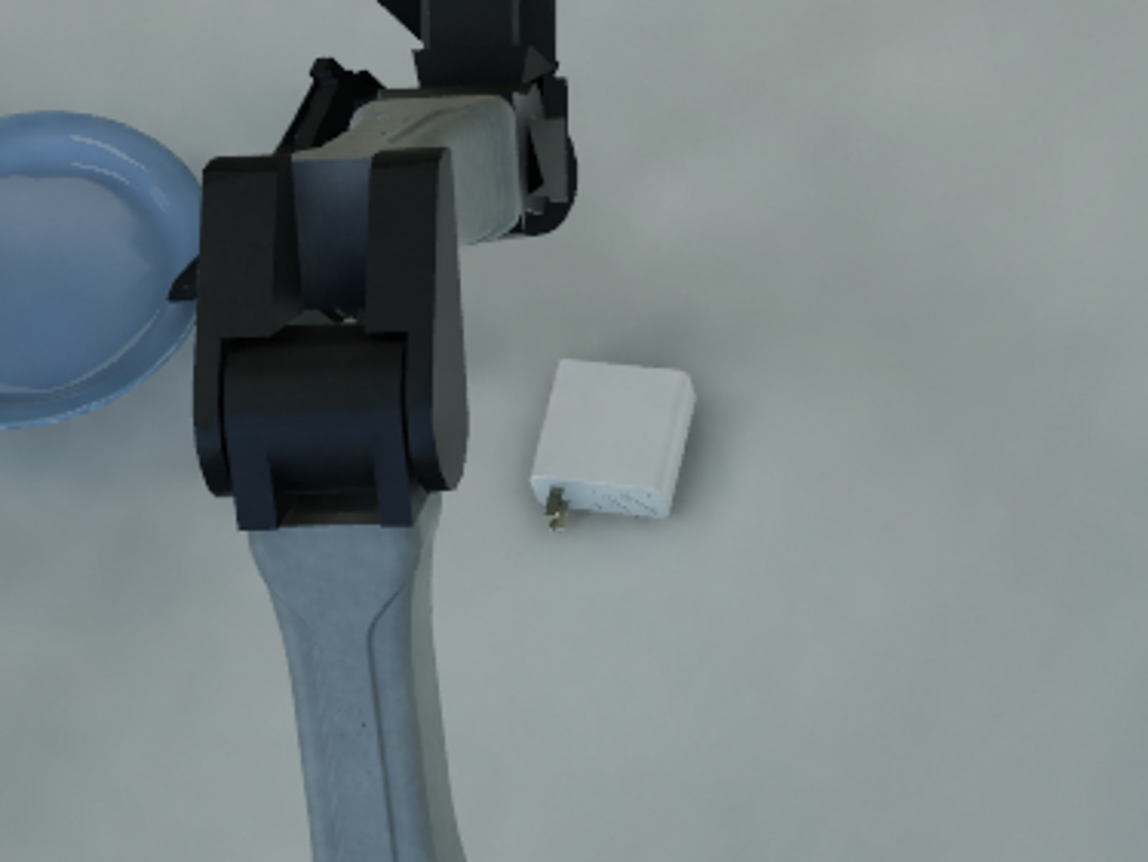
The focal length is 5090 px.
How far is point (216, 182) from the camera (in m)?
1.87
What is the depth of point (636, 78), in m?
2.33
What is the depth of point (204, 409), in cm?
184.8
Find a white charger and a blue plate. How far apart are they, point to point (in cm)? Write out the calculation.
White charger: pixel (636, 455), depth: about 220.7 cm
Blue plate: pixel (10, 203), depth: about 232.9 cm
Gap in the image plane: about 30.2 cm
Depth gap = 232.9 - 220.7 = 12.2 cm
Total distance = sqrt(gap in the image plane^2 + depth gap^2) = sqrt(30.2^2 + 12.2^2) = 32.6 cm
